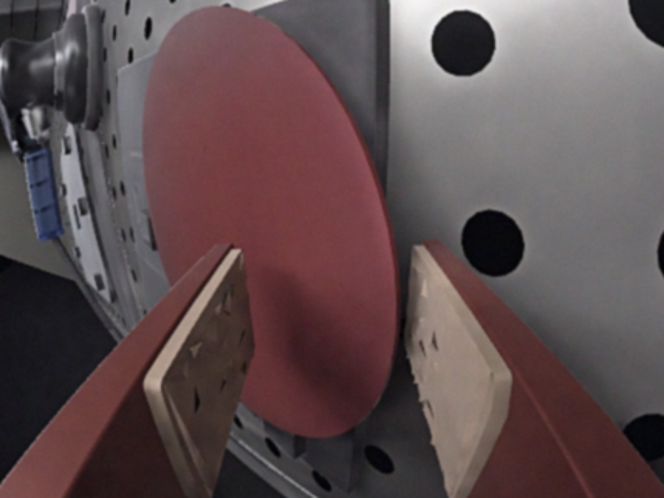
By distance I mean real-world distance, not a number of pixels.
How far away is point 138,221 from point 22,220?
1015 mm

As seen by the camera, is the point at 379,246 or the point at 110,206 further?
the point at 110,206

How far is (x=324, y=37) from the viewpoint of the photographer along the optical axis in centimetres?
6.6

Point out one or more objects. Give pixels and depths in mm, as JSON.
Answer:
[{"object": "red disc", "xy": [248, 172], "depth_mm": 75}]

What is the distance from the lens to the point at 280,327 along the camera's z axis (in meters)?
0.083

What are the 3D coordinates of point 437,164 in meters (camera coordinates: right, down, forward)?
(0.019, -0.015, 0.063)

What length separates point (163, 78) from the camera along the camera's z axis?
0.095 metres

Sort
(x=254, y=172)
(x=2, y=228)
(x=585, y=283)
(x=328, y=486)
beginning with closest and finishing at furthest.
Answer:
(x=585, y=283) < (x=254, y=172) < (x=328, y=486) < (x=2, y=228)

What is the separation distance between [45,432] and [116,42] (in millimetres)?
245

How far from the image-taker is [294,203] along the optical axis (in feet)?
0.222

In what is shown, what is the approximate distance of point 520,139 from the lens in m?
0.051

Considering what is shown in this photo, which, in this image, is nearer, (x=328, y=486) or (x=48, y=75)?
(x=328, y=486)

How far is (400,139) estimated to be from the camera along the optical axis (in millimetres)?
67

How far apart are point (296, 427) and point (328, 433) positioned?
16 mm

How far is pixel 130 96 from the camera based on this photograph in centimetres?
15.6

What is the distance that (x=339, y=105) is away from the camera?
54 mm

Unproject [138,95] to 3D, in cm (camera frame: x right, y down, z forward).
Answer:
(-9.2, -7.5, 14.7)

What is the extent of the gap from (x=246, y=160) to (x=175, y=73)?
0.042 metres
